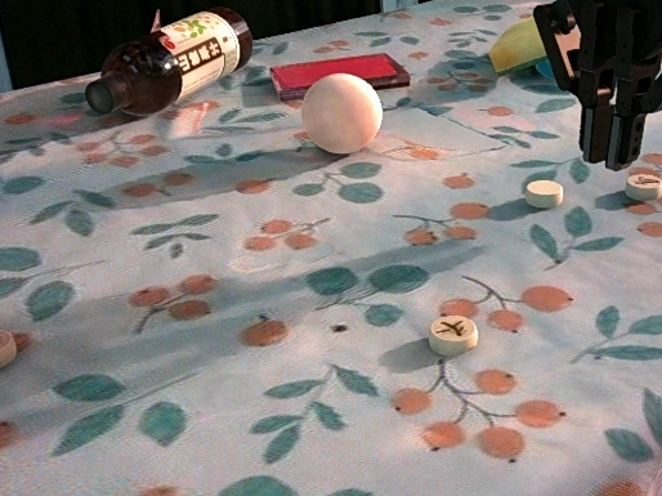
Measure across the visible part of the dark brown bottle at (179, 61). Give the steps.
Actual size ≈ 8.2 cm
Endpoints: (155, 16), (195, 91)
Size in the image = √((195 − 155)² + (91 − 16)²) = 85 px
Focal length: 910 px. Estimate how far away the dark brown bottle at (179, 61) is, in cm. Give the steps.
Depth = focal length × actual size / size in the image = 910 × 8.2 / 85 = 87.8 cm
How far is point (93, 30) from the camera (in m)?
1.081
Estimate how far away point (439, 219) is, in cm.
61.0
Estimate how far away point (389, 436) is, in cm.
41.1
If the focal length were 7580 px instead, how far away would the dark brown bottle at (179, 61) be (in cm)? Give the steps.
Depth = focal length × actual size / size in the image = 7580 × 8.2 / 85 = 731.2 cm
